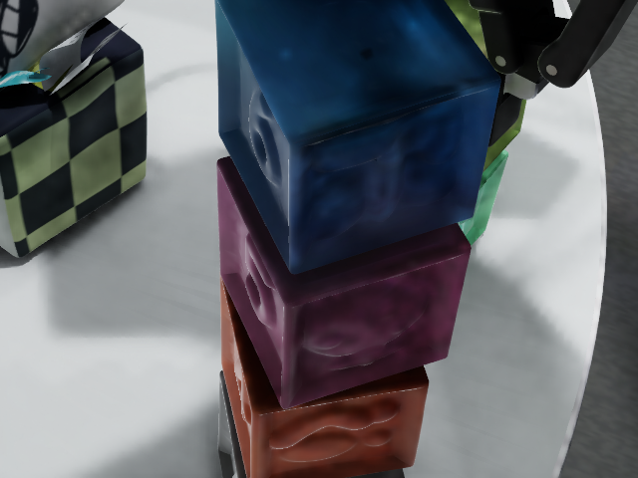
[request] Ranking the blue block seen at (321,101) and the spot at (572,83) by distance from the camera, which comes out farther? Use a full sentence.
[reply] Of the pair the blue block seen at (321,101) and the spot at (572,83), the one farther out is the spot at (572,83).
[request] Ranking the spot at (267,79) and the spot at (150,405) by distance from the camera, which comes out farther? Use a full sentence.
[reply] Of the pair the spot at (267,79) and the spot at (150,405), the one farther out is the spot at (150,405).
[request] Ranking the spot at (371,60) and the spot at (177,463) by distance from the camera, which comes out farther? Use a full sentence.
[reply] Of the pair the spot at (371,60) and the spot at (177,463), the one farther out is the spot at (177,463).
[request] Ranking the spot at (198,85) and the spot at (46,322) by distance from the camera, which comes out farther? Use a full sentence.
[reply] Of the pair the spot at (198,85) and the spot at (46,322), the one farther out is the spot at (198,85).
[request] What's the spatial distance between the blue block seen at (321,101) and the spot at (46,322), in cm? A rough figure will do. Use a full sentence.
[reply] As the crow flies, the blue block seen at (321,101) to the spot at (46,322) is 25 centimetres.
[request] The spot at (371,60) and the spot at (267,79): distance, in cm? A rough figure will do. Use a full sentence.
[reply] In the real scene, the spot at (371,60) and the spot at (267,79) are separated by 3 centimetres, point to point.
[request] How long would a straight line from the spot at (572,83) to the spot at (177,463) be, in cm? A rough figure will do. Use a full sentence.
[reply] As the crow flies, the spot at (572,83) to the spot at (177,463) is 20 centimetres.
